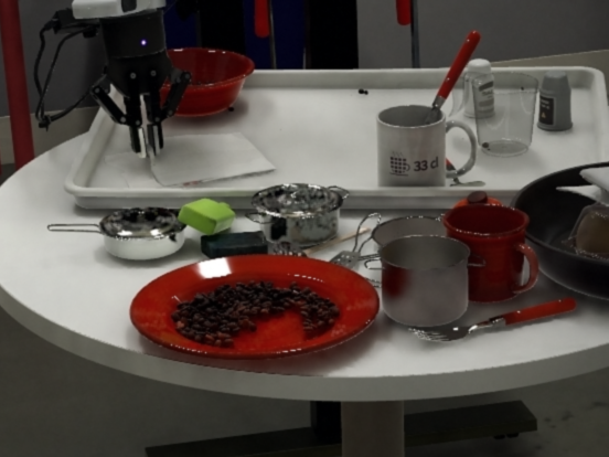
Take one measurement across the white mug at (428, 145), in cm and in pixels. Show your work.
Actual size ≈ 12.1 cm
Edges: (376, 145), (477, 145)
Size in pixels = 477 - 376 = 101 px
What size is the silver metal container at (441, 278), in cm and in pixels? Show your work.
Actual size ≈ 10.5 cm
Edges: (374, 258), (467, 297)
Size in pixels = √((467 - 374)² + (297 - 258)²) = 101 px
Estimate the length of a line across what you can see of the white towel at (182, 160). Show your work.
Actual size ≈ 17.4 cm
Edges: (120, 168), (260, 151)
Size in pixels = √((260 - 120)² + (168 - 151)²) = 141 px
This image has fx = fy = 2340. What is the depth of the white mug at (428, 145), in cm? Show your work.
Distance from the camera = focal length · actual size / size in pixels = 2340 · 12.1 / 101 = 280.3 cm
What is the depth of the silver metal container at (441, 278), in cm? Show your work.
Distance from the camera = focal length · actual size / size in pixels = 2340 · 10.5 / 101 = 243.3 cm
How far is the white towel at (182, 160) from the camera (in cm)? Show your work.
Distance from the camera = focal length · actual size / size in pixels = 2340 · 17.4 / 141 = 288.8 cm
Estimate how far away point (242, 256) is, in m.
2.536
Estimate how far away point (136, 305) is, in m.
2.427
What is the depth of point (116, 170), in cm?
284.9
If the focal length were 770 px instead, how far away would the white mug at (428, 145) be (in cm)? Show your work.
Distance from the camera = focal length · actual size / size in pixels = 770 · 12.1 / 101 = 92.2 cm
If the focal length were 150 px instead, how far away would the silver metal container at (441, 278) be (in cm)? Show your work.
Distance from the camera = focal length · actual size / size in pixels = 150 · 10.5 / 101 = 15.6 cm
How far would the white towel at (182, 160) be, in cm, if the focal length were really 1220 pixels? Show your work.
Distance from the camera = focal length · actual size / size in pixels = 1220 · 17.4 / 141 = 150.6 cm
